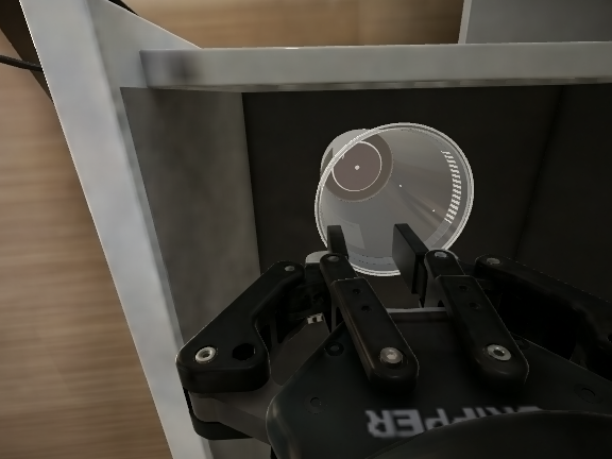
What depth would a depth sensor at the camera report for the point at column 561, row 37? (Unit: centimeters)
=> 32.3 centimeters
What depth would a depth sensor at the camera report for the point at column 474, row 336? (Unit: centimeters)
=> 7.6 centimeters
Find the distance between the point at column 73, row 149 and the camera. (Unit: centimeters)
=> 9.3 centimeters
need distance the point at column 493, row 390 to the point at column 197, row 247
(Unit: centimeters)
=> 13.1 centimeters
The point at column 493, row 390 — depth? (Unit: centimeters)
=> 7.0 centimeters
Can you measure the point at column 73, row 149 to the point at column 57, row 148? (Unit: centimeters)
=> 47.3 centimeters
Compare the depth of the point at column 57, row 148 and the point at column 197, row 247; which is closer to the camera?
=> the point at column 197, row 247
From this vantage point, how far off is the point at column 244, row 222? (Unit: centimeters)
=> 29.6 centimeters
